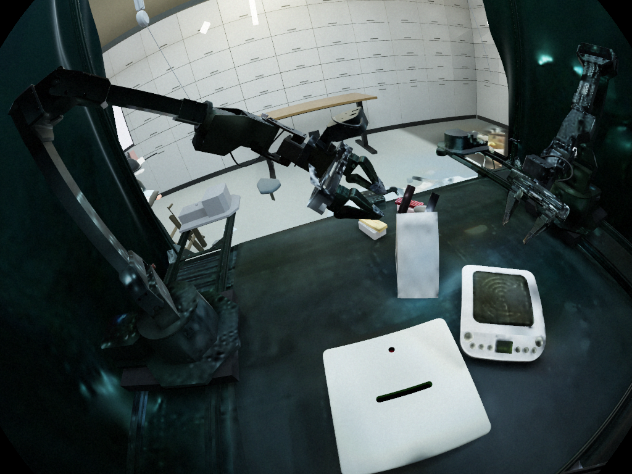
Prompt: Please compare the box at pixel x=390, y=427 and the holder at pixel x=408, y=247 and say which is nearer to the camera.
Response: The box.

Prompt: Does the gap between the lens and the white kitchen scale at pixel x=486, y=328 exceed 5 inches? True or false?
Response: True.

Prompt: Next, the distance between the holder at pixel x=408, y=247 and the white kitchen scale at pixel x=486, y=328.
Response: 7.5 inches.

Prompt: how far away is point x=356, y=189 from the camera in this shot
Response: 13.7 inches.

